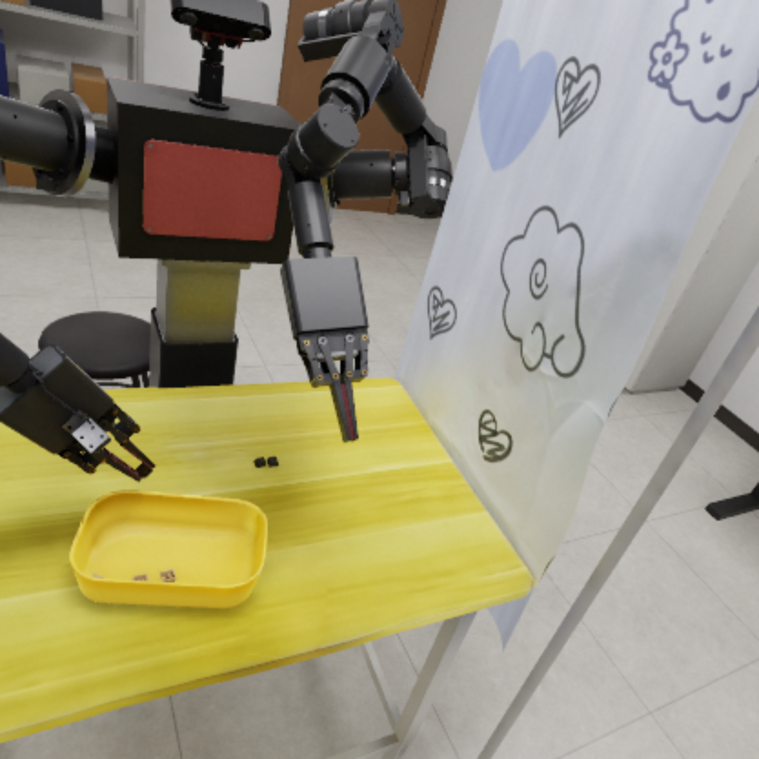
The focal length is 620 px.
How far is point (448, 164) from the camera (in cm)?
123.9
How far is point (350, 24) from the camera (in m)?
0.937
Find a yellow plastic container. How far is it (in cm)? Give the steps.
Position in the image: (224, 570)
Endpoints: (165, 605), (170, 493)
Size in the image = sqrt((170 - 165)**2 + (605 - 493)**2) = 112 px
Physical size ~ 16.5 cm
Distance from the camera = focal length * physical size / size in the image = 620 * 16.5 / 112 = 91.3 cm
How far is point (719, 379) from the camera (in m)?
0.765
